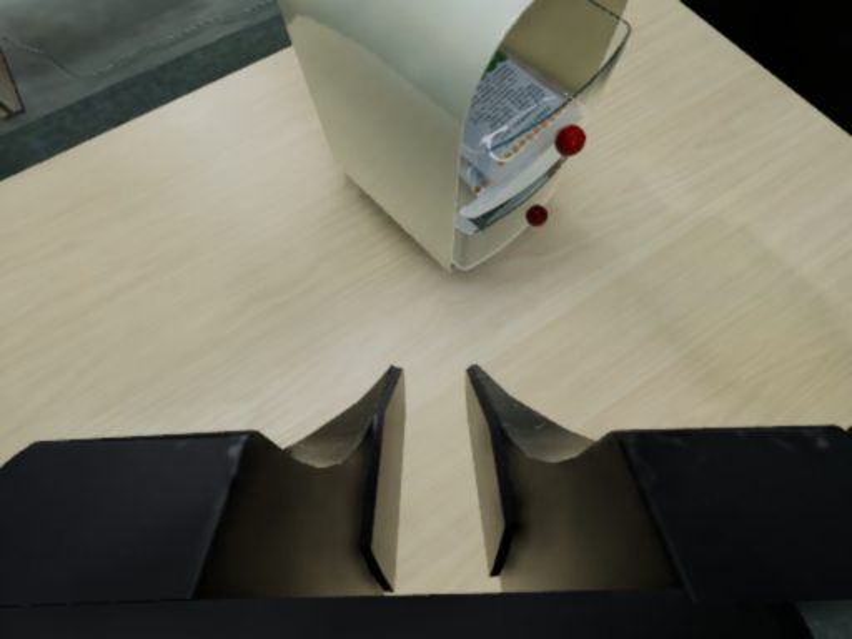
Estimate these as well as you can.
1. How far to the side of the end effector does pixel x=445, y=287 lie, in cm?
1.7 centimetres to the right.
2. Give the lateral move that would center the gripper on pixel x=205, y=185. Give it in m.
0.211 metres to the left.
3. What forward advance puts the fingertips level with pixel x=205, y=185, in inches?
About 10.8 inches.
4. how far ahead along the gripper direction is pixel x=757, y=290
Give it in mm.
About 154 millimetres.
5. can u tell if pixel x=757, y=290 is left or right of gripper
Right.
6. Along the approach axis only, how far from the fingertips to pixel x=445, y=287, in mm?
About 167 millimetres.
